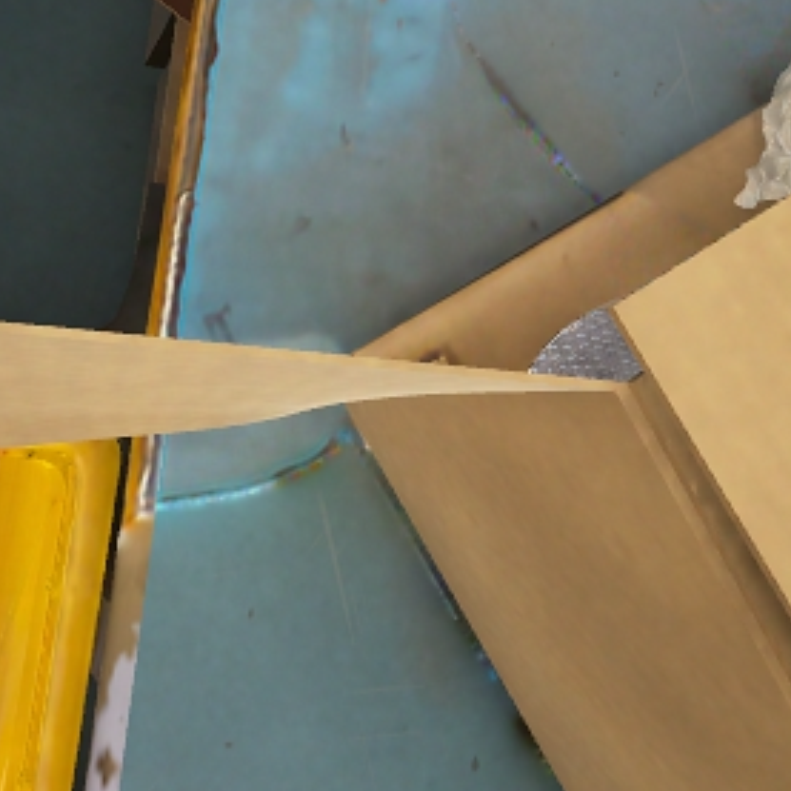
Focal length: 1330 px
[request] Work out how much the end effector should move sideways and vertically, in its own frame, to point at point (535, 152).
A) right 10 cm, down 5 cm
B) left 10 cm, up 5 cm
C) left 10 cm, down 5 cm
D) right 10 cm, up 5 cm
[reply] A
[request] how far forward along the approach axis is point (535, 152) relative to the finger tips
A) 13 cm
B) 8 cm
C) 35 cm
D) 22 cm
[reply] C
